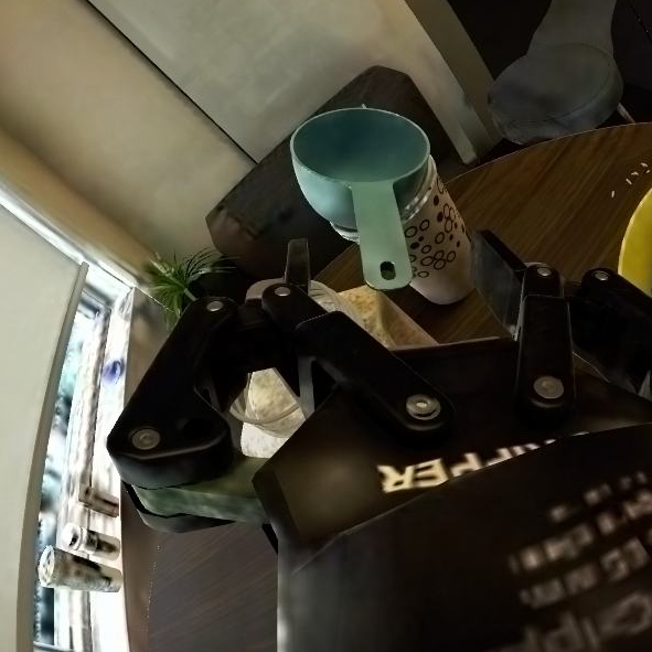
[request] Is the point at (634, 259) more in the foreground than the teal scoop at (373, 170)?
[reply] yes
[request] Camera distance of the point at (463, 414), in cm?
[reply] Maybe 8.0 centimetres.
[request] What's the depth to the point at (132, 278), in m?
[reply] It's about 1.511 metres away.
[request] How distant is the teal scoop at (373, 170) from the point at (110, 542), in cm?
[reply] ~88.7 centimetres
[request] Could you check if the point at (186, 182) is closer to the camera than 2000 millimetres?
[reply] yes
